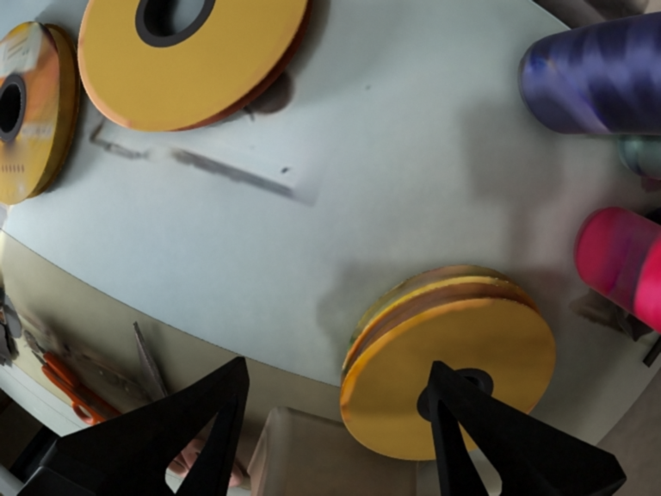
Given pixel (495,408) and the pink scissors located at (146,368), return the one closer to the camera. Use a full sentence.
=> Of pixel (495,408) and the pink scissors located at (146,368), the one in front from the camera's view is pixel (495,408).
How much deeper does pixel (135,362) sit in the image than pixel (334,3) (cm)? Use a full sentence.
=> Along the optical axis, pixel (135,362) is offset behind pixel (334,3) by 7.3 centimetres.
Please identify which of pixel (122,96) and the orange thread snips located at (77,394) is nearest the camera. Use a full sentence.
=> When pixel (122,96) and the orange thread snips located at (77,394) are compared by distance to the camera, the closer is pixel (122,96).
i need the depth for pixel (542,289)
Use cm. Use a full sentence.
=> Pixel (542,289) appears at a camera distance of 15.4 centimetres.
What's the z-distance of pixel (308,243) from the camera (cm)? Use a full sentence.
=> Pixel (308,243) appears at a camera distance of 15.1 centimetres.
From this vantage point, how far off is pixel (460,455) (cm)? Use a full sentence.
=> Pixel (460,455) sits 8.2 centimetres from the camera.
